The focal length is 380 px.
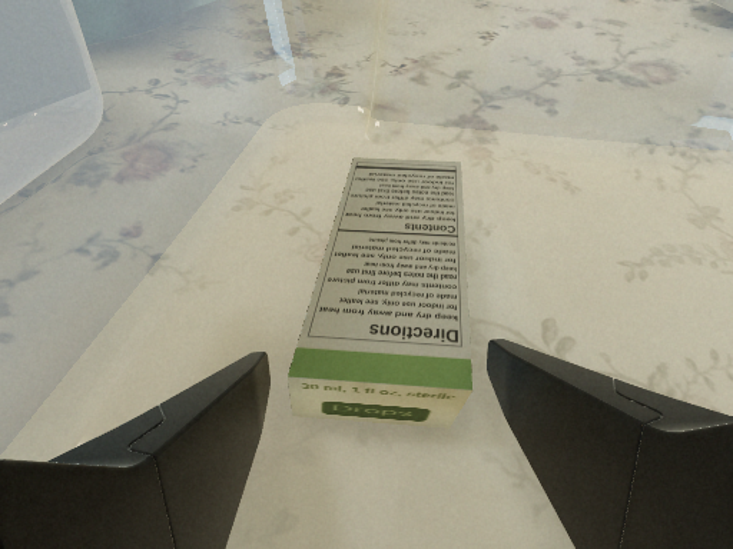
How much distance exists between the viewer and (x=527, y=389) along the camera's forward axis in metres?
0.086

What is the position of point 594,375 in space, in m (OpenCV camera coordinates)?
(0.045, 0.020, 0.076)

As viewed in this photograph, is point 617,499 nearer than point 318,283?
Yes

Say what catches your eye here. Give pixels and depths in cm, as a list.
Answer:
- small carton (382, 273): 11.7 cm

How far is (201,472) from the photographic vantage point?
0.066 metres

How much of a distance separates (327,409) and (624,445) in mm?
70

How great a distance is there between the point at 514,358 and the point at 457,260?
1.55 inches

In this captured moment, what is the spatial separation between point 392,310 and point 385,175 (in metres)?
0.067

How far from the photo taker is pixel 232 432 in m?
0.079

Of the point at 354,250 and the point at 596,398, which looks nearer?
the point at 596,398

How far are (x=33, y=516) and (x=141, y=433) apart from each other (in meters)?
0.024

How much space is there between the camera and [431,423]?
0.107 m

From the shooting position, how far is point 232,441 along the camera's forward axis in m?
0.079

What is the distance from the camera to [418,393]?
0.312 feet

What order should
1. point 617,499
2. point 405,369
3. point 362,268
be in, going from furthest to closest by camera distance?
point 362,268 → point 405,369 → point 617,499

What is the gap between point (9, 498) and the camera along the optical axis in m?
0.034

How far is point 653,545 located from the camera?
0.057 m

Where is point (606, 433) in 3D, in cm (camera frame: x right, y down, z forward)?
(4.0, 2.6, 6.4)
